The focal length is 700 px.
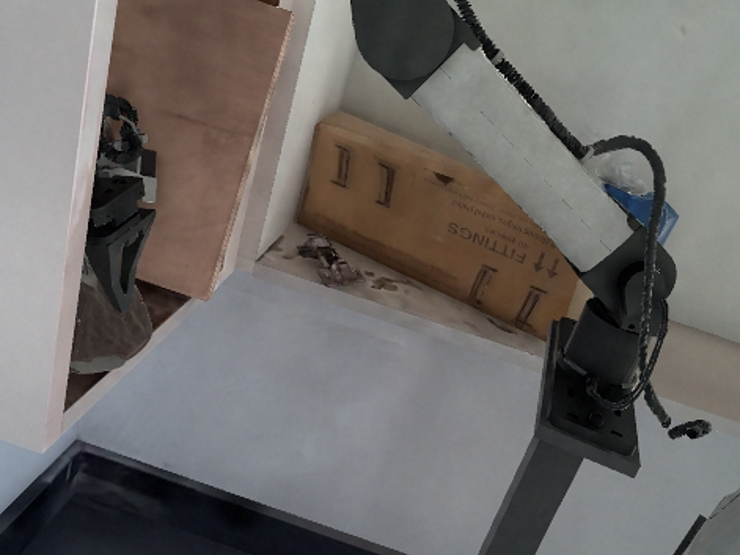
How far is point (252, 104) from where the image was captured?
0.632m

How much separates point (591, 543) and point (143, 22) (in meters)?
1.037

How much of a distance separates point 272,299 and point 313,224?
9.78 inches

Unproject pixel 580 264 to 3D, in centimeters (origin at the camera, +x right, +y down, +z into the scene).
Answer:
(16.2, -1.0, 53.1)

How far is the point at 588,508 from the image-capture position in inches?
45.15

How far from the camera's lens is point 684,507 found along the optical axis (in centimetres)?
111.3

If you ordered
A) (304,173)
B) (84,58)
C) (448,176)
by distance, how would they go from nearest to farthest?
(84,58), (448,176), (304,173)

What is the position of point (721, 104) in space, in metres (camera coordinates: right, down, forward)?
(0.451, -0.222, 0.877)

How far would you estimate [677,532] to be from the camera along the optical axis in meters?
1.132

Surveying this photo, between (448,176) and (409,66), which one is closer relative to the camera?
(409,66)

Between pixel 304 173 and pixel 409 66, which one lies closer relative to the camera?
pixel 409 66

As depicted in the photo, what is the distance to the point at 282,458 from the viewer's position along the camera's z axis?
122.3 centimetres

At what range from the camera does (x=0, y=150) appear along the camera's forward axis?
15.57 inches

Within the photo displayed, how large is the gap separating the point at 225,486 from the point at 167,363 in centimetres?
25.3

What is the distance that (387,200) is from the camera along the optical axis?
0.840 metres

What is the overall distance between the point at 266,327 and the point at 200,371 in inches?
5.92

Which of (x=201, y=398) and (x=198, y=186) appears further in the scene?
(x=201, y=398)

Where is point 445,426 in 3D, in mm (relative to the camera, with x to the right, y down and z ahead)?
(123, 244, 1141)

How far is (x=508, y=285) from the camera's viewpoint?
79.7 centimetres

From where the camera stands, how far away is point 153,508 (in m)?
1.289

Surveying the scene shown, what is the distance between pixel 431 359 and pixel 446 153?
1.080 ft

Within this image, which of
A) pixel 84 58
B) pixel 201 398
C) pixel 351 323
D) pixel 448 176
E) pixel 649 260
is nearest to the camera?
pixel 84 58

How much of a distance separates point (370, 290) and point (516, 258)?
0.168 m
